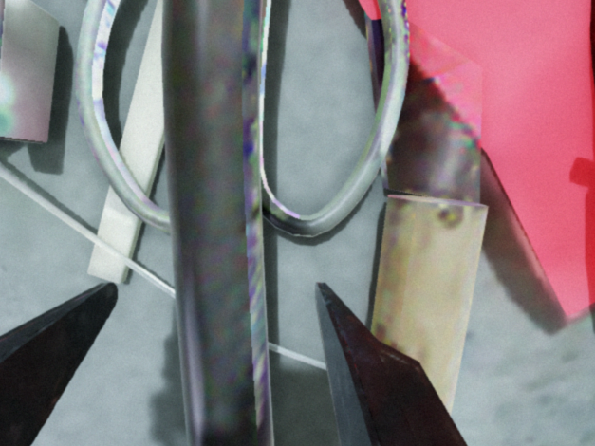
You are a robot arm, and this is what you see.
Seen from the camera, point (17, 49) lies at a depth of 7.8 centimeters.
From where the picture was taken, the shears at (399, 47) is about 9.3 centimeters away.
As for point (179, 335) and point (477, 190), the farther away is point (477, 190).
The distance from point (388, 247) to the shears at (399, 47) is 6.8 centimeters.
